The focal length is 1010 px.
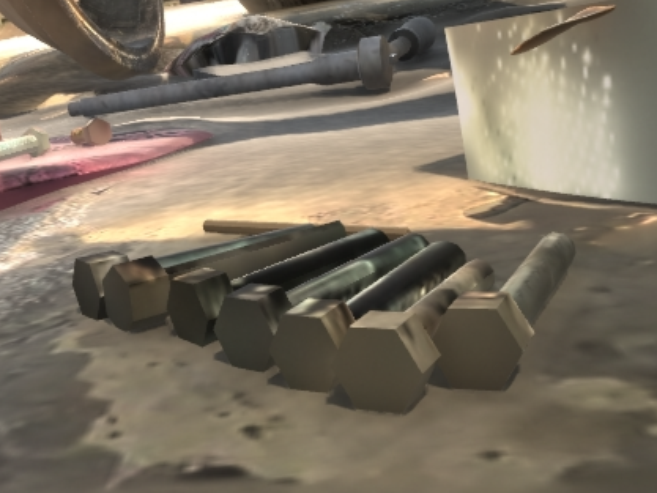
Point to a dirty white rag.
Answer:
(270, 43)

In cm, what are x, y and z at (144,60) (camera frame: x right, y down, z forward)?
(-19.7, -19.8, 107.3)

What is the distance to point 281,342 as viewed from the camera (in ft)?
0.736

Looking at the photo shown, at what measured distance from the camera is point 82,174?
0.498m

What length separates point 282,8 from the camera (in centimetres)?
147.9

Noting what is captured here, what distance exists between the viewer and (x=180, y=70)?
117.7cm

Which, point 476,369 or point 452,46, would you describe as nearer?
point 476,369

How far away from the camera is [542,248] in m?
0.266

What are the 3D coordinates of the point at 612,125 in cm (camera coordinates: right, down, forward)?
(9.2, -3.9, 33.3)

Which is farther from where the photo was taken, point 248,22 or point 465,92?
point 248,22

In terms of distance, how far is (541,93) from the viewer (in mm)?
356

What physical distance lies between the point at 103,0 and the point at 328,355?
1.057 metres

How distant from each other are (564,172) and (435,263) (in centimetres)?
10.4

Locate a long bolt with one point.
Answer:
(397, 353)

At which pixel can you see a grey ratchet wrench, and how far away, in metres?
(378,57), 0.754 metres

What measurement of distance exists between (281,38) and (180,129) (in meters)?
0.522

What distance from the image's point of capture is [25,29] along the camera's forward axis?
3.183 feet

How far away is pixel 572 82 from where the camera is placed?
342 mm

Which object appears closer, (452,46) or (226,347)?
(226,347)

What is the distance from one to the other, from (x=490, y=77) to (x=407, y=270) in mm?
137
